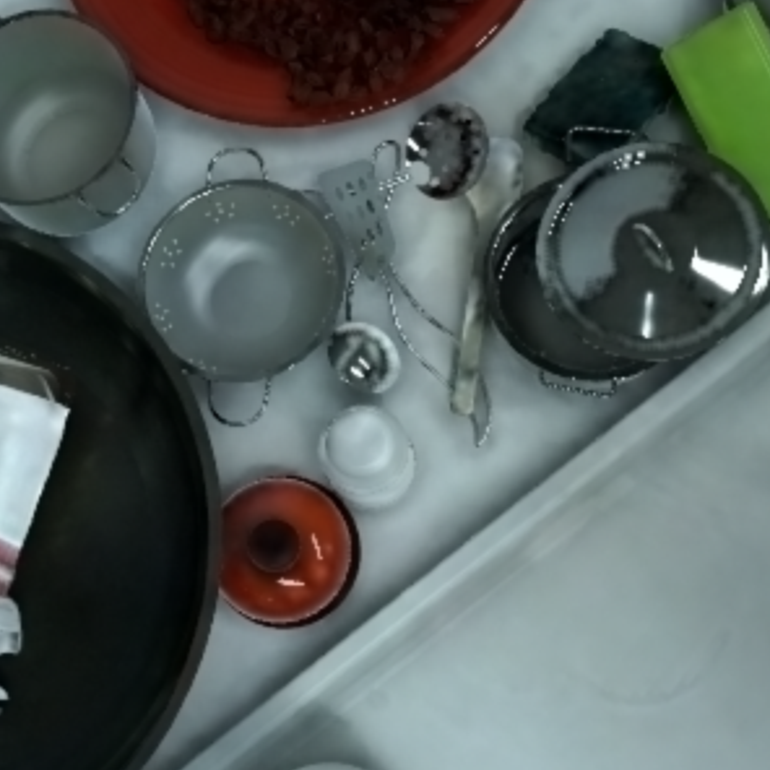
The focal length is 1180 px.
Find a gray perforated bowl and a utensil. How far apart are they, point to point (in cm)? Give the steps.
Gray perforated bowl: at (240, 287), depth ≈ 57.5 cm
Utensil: at (373, 251), depth ≈ 56.5 cm
Gap in the image plane ≈ 6.6 cm
Depth gap = 57.5 - 56.5 = 1.0 cm
Total distance = √(gap in the image plane² + depth gap²) = √(6.6² + 1.0²) = 6.7 cm
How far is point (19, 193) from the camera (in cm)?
61.1
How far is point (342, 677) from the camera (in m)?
0.52
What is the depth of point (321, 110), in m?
0.57
